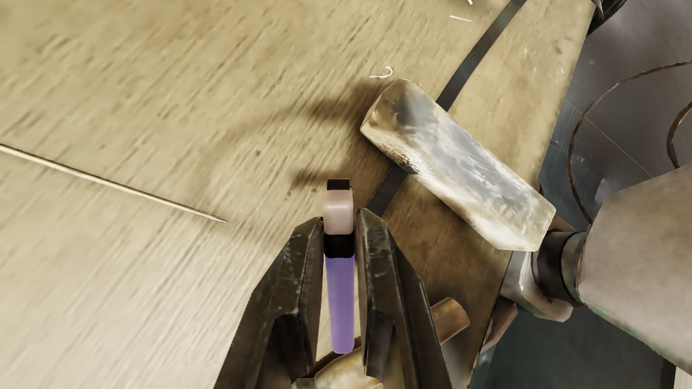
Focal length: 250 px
Which is closest to the camera between the wooden skewer at 57,166 and the purple lighter at 342,296?

purple lighter

In this image, which is closer: the black strap at 458,80 or the whitish-grey rectangular block at 476,182?

whitish-grey rectangular block

Can you tell me which is farther away, the surface at 398,115 or the surface at 506,96?

surface at 506,96

Of the surface at 363,75 and the surface at 11,286, which sits deeper in the scene?

surface at 363,75

which one is more distant the surface at 511,117 or the surface at 247,294

surface at 511,117

